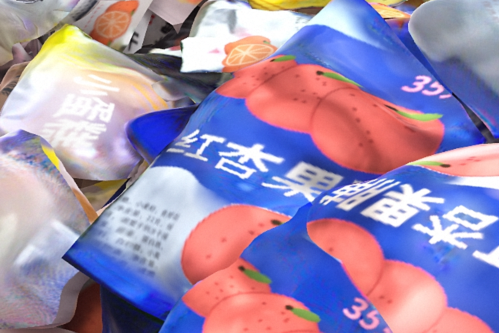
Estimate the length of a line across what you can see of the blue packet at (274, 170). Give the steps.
True span ≈ 22.4 cm
Edges: (112, 293), (419, 61)
Apparent span = √((419 − 112)² + (293 − 61)²) = 385 px
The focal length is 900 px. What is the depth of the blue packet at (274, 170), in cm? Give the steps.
Distance = focal length × true span ÷ apparent span = 900 × 22.4 ÷ 385 = 52.4 cm
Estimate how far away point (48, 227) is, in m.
0.47
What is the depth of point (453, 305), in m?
0.40
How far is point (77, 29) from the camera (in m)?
0.55
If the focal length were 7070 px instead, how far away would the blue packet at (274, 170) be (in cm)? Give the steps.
Distance = focal length × true span ÷ apparent span = 7070 × 22.4 ÷ 385 = 411.3 cm
